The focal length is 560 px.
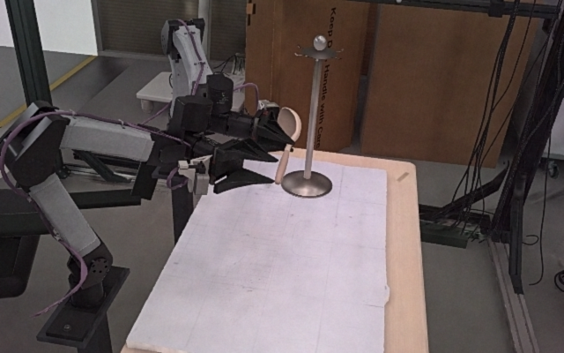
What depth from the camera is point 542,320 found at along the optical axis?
209.1 centimetres

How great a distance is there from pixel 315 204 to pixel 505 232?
126.6 centimetres

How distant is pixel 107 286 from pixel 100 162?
160.2 centimetres

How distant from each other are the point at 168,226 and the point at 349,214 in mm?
1208

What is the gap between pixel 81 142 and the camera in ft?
3.19

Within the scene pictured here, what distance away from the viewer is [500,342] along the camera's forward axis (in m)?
1.99

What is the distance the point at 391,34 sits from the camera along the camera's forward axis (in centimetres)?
277.2

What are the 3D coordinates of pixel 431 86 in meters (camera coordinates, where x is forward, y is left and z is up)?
(2.873, -0.761, 0.460)

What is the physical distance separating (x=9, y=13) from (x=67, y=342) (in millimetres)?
1721

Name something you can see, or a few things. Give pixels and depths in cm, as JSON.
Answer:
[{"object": "steel utensil stand", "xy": [315, 181], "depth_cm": 158.7}]

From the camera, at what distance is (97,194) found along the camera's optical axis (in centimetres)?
189.5

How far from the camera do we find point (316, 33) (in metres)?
2.57

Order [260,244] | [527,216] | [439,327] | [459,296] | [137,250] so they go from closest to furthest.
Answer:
1. [260,244]
2. [439,327]
3. [459,296]
4. [137,250]
5. [527,216]

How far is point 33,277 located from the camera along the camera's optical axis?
217.1 centimetres

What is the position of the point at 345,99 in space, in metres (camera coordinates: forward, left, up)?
(2.990, -0.339, 0.409)

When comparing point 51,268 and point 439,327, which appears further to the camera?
point 51,268

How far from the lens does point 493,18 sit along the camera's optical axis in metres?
2.66

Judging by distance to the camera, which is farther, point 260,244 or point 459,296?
point 459,296
